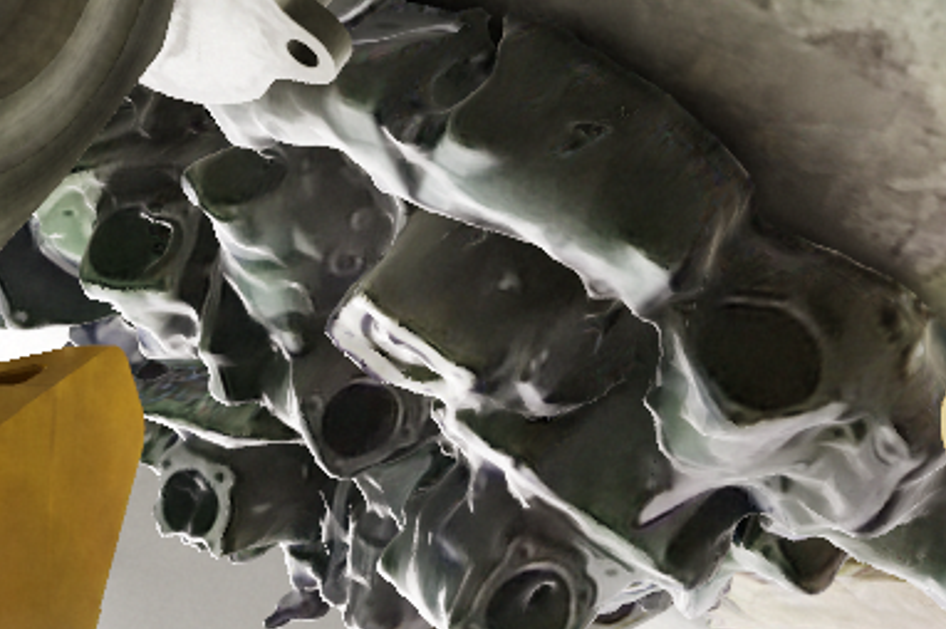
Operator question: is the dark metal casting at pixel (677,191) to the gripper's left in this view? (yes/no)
no
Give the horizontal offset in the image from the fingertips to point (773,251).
13.5 cm to the right
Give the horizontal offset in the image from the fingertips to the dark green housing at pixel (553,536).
1.9 cm to the right
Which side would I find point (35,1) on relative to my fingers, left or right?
left
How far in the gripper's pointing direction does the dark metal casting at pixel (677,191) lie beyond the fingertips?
about 31.4 cm
